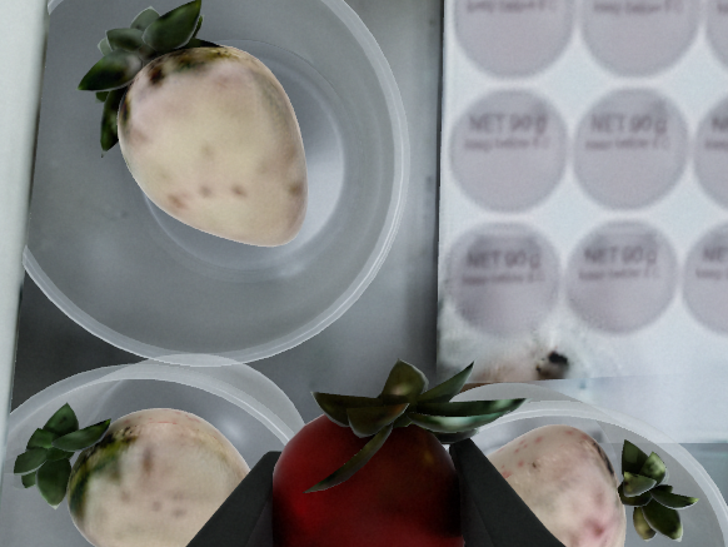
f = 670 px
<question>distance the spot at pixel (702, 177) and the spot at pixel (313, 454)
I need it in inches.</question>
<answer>6.9 inches.</answer>
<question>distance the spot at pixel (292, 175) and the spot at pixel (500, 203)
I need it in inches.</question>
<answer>2.7 inches.</answer>
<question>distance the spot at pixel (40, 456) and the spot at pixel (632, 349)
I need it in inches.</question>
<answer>7.2 inches.</answer>
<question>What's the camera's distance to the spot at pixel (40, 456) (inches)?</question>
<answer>7.4 inches.</answer>
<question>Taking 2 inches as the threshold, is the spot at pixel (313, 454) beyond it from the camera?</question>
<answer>Yes.</answer>
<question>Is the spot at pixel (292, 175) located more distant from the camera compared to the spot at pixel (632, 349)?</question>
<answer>No.</answer>
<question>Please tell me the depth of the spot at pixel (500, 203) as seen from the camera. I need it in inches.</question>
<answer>8.2 inches.</answer>
